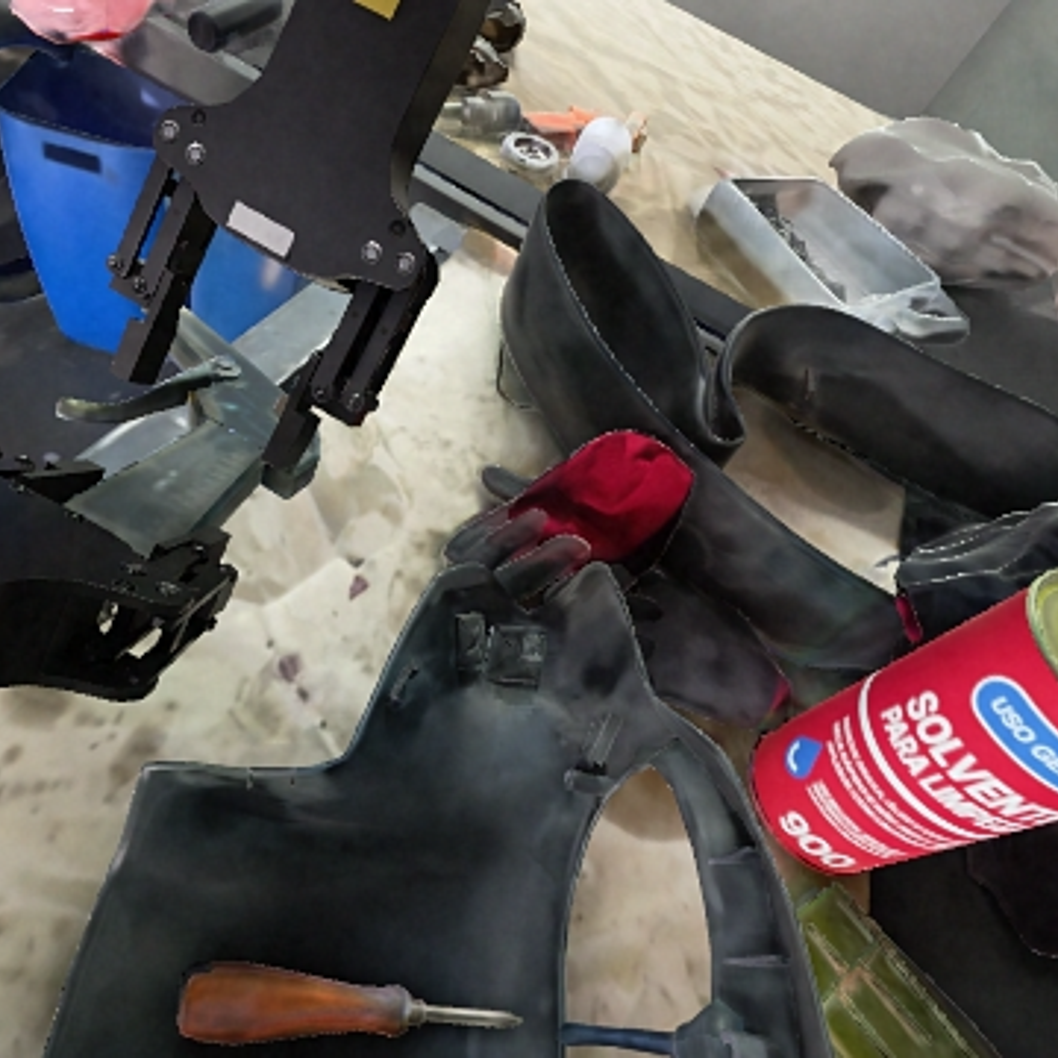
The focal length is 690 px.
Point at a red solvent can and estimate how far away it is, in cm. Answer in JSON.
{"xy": [844, 794], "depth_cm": 34.0}
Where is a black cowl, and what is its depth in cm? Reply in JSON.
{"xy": [474, 774], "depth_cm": 32.1}
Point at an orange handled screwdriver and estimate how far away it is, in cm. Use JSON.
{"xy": [207, 1000], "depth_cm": 26.1}
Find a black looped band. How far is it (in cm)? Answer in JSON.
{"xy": [580, 336], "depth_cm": 46.7}
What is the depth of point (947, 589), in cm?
38.2
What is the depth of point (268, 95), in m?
0.193
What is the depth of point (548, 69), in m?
0.920
